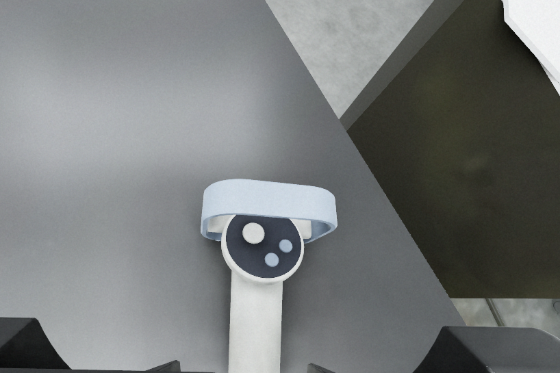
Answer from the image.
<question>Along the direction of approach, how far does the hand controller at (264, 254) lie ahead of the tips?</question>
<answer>42 millimeters.</answer>
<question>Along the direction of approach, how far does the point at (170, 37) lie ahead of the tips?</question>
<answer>205 millimeters.</answer>
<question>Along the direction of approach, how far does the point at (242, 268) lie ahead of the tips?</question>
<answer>32 millimeters.</answer>
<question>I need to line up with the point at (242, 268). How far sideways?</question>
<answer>1 millimeter to the left.</answer>
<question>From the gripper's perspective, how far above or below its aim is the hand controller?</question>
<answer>46 millimeters up.</answer>
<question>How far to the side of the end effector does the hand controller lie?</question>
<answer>13 millimeters to the right.</answer>
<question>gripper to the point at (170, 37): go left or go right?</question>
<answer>Left.</answer>
